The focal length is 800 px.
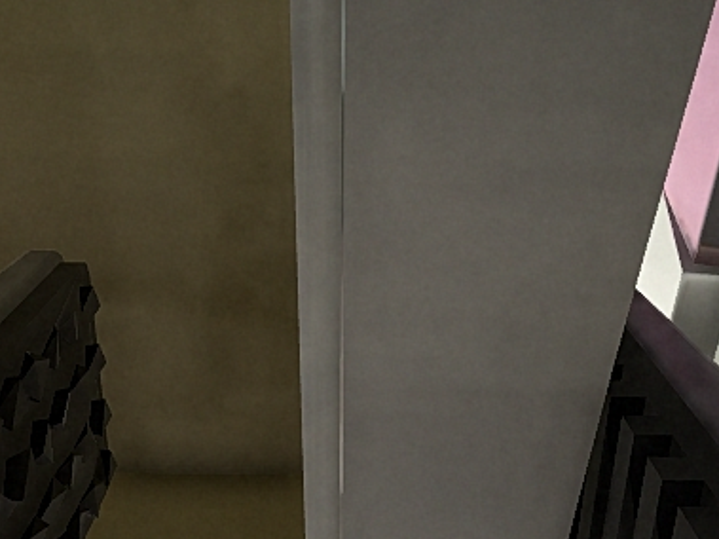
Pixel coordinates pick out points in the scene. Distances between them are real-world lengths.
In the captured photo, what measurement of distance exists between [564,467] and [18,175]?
4.60 inches

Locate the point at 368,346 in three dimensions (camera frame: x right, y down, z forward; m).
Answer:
(0.000, 0.004, 0.043)

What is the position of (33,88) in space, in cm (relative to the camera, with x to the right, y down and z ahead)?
(-5.2, -2.9, 12.8)

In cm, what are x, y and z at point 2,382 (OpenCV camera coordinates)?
(-2.3, 0.7, 5.1)

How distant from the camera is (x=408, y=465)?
0.154 ft

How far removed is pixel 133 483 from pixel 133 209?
2.51 inches

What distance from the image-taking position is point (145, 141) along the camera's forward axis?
13.3cm

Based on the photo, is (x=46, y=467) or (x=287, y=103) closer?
(x=46, y=467)

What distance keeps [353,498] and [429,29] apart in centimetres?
2.8

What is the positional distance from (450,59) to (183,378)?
0.436 feet

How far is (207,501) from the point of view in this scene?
0.540 ft

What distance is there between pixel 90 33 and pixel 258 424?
0.082 m

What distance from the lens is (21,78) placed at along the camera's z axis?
0.418 ft

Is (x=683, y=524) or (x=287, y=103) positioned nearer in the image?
(x=683, y=524)

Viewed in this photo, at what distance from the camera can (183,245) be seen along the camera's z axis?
5.63 inches

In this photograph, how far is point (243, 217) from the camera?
0.460ft

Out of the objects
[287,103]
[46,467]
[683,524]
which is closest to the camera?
[683,524]

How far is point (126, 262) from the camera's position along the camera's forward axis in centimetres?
14.5

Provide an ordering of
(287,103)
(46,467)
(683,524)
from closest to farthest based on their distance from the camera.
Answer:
1. (683,524)
2. (46,467)
3. (287,103)

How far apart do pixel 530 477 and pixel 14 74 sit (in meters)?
0.112

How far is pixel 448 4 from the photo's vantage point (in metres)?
0.034

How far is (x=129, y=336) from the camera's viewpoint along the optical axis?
15.3 cm
